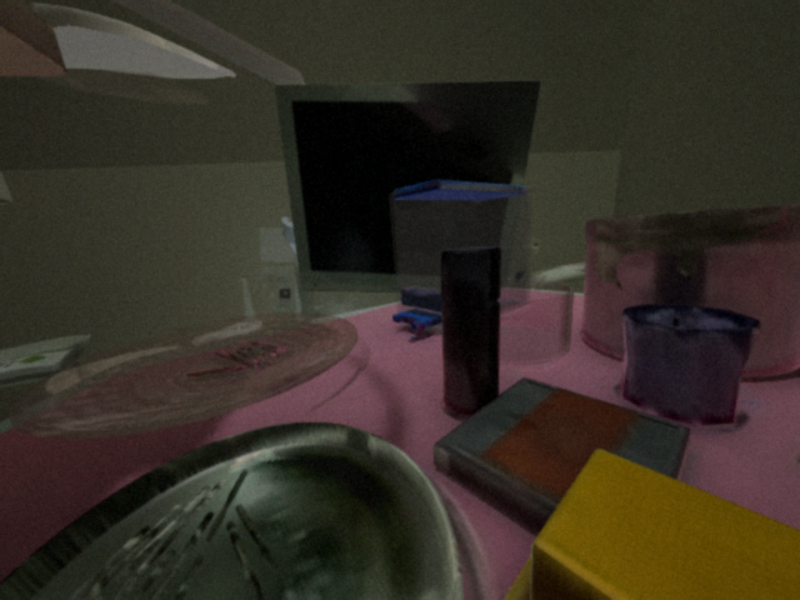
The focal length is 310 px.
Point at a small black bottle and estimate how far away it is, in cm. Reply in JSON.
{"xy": [468, 333], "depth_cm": 9.3}
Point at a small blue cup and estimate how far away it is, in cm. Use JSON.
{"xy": [658, 368], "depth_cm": 8.9}
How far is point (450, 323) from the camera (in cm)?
9.6
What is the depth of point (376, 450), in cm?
7.8
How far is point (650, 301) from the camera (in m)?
0.12
